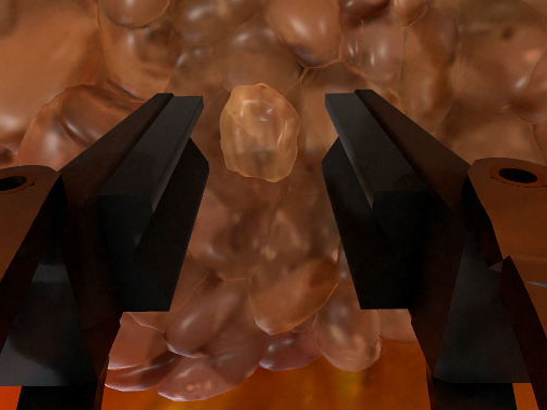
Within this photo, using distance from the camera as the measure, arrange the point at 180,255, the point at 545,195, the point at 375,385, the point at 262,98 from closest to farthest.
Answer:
the point at 545,195, the point at 180,255, the point at 262,98, the point at 375,385

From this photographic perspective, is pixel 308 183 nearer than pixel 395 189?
No

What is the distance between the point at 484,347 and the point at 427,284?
10 mm

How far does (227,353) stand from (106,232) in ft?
0.265

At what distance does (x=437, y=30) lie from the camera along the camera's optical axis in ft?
0.384

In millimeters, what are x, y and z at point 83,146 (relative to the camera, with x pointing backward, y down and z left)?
(-97, -14, 45)

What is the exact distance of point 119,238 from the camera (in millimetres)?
61

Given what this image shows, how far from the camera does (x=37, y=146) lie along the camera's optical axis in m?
0.096

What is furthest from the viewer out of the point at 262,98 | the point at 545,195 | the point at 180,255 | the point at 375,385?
the point at 375,385

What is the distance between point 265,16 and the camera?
0.115 meters

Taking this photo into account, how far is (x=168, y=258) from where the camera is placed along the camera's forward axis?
72mm

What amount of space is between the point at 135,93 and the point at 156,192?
6.4cm

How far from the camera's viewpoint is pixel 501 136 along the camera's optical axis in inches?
4.35

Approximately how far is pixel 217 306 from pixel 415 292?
0.072 m

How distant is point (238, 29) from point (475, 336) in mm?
96

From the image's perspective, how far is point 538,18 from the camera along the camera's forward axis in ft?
0.356

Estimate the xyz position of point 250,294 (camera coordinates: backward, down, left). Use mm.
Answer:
(-126, 27, 7)

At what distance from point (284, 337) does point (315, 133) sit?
0.219 ft

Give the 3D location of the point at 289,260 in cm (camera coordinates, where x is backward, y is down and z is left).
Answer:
(-12.0, 1.6, -0.5)

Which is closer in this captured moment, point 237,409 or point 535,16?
point 535,16

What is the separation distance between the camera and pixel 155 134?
0.079m

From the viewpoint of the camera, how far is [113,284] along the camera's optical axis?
6.3 cm

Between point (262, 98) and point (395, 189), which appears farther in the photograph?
point (262, 98)
